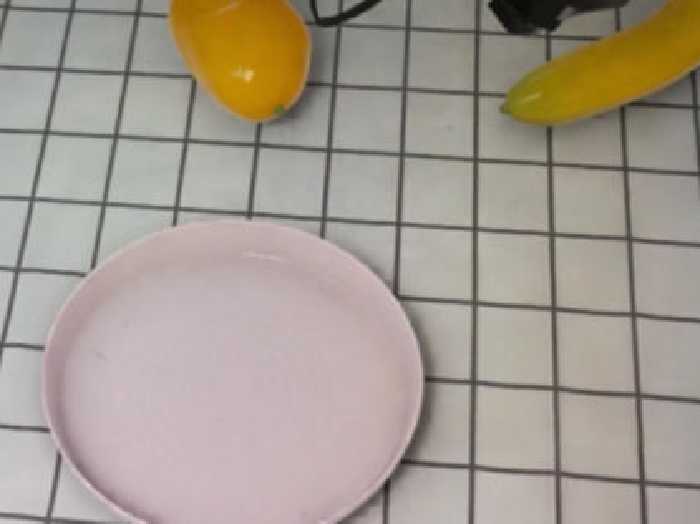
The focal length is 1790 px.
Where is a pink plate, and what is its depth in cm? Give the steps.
Location: (181, 319)
Opposite edges: (41, 371), (422, 371)
Apparent size = 422 - 41 = 381 px
Real size ≈ 18.6 cm
Distance = focal length · real size / apparent size = 1790 · 18.6 / 381 = 87.4 cm
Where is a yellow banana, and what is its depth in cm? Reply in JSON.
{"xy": [569, 75], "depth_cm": 95.7}
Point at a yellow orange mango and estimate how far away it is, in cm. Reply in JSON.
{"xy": [214, 27], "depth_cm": 97.0}
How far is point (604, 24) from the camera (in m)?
1.027
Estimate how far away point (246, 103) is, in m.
0.958
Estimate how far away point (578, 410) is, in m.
0.867
